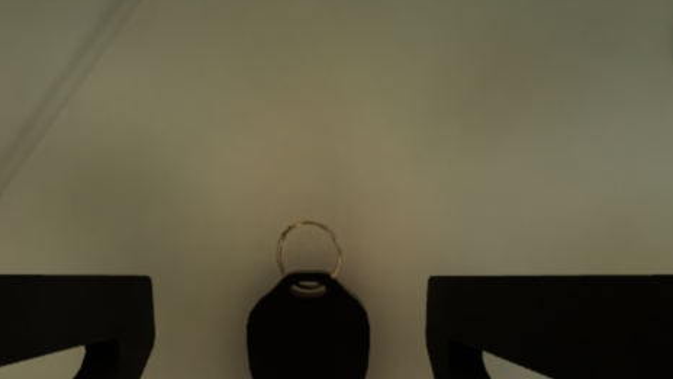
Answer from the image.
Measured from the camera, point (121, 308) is 7.1 cm away.
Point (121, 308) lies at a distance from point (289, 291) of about 5.2 cm.
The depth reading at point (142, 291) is 7.9 cm.
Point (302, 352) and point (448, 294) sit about 5.9 cm from each other.
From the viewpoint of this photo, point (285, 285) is 11.7 cm away.
